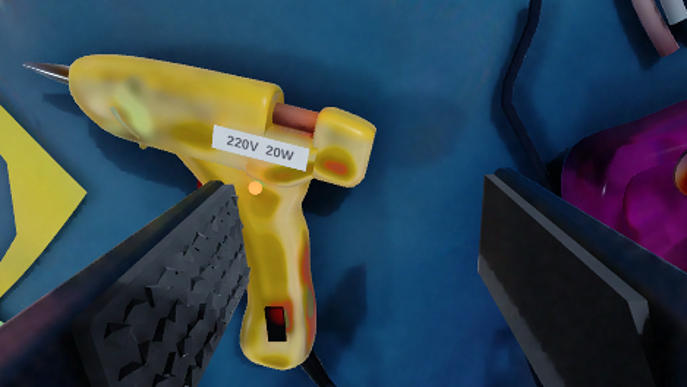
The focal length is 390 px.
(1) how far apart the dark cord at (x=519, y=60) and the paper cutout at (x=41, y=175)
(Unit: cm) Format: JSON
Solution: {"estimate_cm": 19.0}
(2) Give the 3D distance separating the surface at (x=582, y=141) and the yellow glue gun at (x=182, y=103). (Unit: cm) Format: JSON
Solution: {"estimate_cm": 13.2}
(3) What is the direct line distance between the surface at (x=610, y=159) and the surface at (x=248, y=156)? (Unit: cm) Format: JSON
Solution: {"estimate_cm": 11.0}
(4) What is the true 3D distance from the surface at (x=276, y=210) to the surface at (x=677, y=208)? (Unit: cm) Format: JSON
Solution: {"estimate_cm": 12.2}
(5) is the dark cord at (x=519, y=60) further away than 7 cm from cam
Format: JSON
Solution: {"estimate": true}
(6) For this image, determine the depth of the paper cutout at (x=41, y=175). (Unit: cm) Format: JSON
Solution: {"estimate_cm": 16.6}
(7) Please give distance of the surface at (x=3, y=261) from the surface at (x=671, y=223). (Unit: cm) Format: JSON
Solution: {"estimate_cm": 26.2}
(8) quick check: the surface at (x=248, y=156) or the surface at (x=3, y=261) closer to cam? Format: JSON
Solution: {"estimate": "surface at (x=248, y=156)"}
